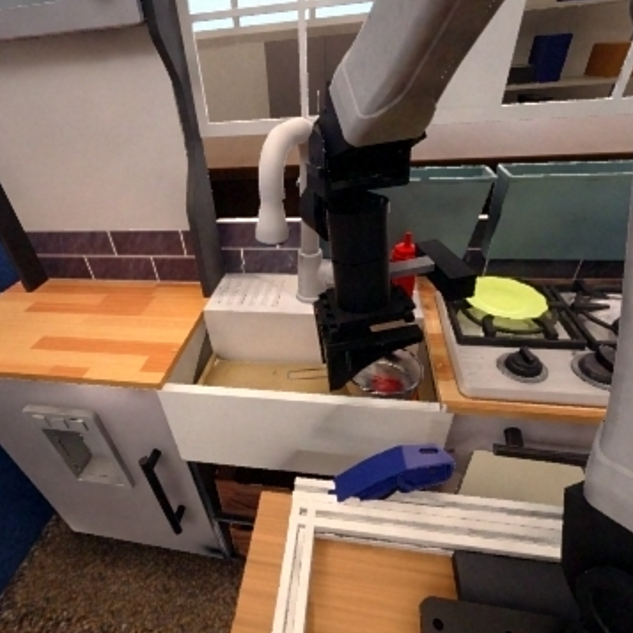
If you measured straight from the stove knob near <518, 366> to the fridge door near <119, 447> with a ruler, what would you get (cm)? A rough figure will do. 54 cm.
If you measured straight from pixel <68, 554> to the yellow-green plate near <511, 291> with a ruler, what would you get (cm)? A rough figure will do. 99 cm.
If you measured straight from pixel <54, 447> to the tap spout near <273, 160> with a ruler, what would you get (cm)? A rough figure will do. 53 cm.
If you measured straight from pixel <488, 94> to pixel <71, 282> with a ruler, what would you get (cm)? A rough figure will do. 70 cm.
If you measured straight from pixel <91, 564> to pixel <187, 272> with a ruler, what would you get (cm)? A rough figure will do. 66 cm.
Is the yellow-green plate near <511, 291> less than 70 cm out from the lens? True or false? True.
